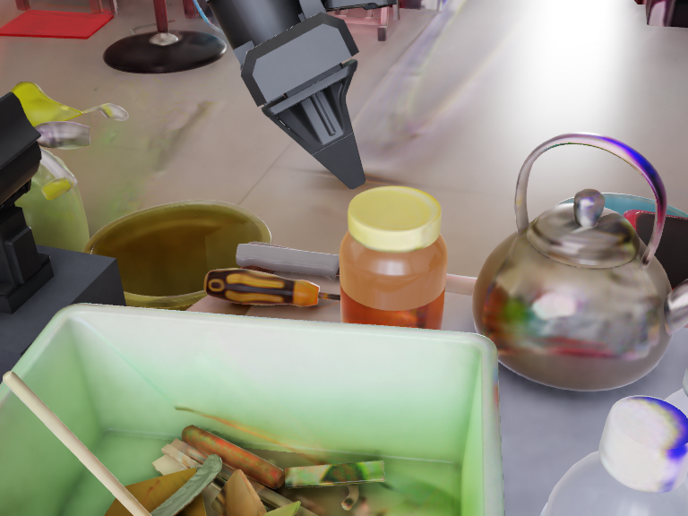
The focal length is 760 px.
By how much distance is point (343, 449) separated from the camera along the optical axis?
571mm

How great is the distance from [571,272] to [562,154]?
5.071ft

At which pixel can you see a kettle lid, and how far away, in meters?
[563,238], 0.603 meters

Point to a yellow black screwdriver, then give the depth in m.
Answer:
(244, 282), 0.715 m

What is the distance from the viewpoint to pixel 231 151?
2100mm

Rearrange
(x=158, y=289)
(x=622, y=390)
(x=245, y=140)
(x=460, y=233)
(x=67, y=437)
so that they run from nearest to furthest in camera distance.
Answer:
(x=67, y=437)
(x=622, y=390)
(x=158, y=289)
(x=460, y=233)
(x=245, y=140)

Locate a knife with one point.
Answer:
[316,266]

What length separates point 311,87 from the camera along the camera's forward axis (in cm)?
41.6

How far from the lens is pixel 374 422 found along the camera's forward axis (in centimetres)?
55.3

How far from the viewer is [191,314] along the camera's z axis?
1.755ft

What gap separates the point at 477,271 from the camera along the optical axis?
1595 mm

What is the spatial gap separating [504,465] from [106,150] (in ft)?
5.882

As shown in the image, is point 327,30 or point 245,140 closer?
point 327,30

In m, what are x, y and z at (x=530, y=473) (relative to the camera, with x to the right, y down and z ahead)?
(0.137, 0.158, 0.558)

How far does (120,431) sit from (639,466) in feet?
1.398

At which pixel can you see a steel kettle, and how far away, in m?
[556, 307], 0.594 m

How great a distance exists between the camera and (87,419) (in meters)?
0.567

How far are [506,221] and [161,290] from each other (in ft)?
2.700

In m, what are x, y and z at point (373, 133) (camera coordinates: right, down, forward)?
(0.083, -0.355, 2.187)

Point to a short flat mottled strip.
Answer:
[339, 475]

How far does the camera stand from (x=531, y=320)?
603 millimetres

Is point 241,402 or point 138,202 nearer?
point 241,402
